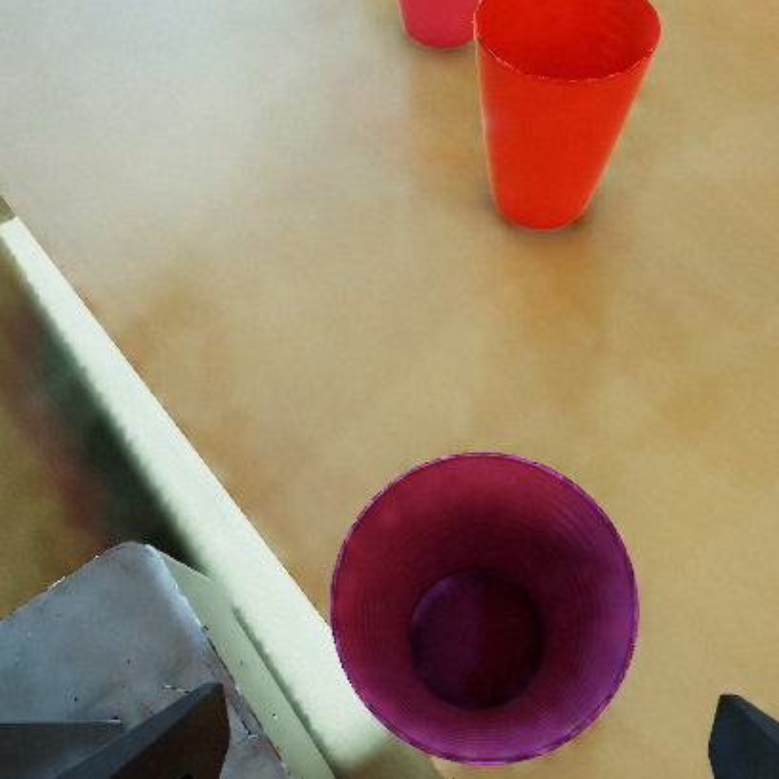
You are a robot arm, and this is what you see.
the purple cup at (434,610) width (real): 77 mm.
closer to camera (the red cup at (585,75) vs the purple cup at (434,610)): The purple cup.
